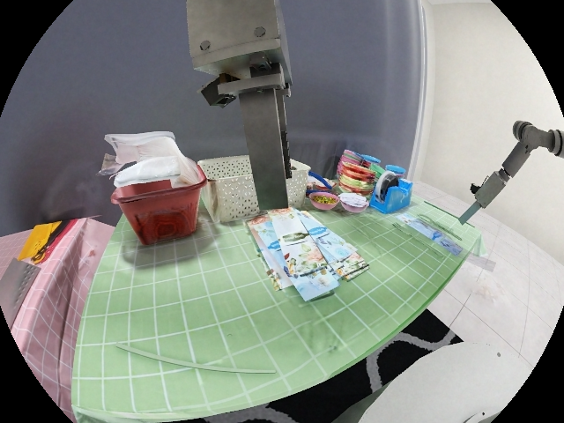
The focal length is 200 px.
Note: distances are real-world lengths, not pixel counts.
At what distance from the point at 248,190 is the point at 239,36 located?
1.203 feet

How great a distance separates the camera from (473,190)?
0.376 meters

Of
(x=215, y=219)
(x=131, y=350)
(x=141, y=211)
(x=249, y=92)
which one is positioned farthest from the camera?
(x=215, y=219)

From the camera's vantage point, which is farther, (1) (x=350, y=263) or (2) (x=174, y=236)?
(2) (x=174, y=236)

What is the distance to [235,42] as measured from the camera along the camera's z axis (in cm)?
6.9

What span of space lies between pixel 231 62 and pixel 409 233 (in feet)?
1.601

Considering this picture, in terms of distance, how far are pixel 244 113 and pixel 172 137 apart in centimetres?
39.6

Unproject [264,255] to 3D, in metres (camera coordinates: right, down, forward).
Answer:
(-0.029, 0.073, 0.337)

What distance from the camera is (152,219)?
0.312m

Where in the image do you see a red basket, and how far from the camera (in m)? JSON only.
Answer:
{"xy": [154, 224], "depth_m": 0.318}

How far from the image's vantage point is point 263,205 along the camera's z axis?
160 mm

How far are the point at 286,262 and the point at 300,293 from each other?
61 mm

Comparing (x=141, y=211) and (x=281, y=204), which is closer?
(x=281, y=204)

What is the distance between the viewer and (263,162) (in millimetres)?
141

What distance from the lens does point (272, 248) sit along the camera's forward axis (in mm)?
346

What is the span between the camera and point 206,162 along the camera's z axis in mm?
529

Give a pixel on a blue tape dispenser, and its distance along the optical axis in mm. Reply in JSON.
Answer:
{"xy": [389, 197], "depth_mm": 499}

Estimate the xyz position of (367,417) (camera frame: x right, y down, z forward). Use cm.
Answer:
(11.6, 27.7, 15.7)

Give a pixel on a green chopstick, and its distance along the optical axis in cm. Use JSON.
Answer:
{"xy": [132, 350], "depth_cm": 15.0}

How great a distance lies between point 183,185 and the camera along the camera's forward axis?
1.037 feet
